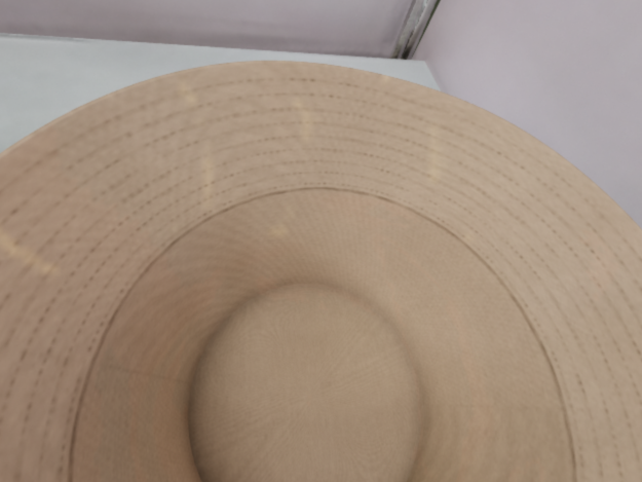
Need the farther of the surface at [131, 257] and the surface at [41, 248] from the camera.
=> the surface at [131, 257]
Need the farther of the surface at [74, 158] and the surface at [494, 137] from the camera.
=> the surface at [494, 137]
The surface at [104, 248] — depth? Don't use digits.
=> one hundred eight millimetres
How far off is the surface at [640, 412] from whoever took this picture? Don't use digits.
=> one hundred twenty-one millimetres
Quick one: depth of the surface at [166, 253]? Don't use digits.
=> one hundred twenty-eight millimetres
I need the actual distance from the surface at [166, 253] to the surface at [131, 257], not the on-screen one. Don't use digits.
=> fourteen millimetres
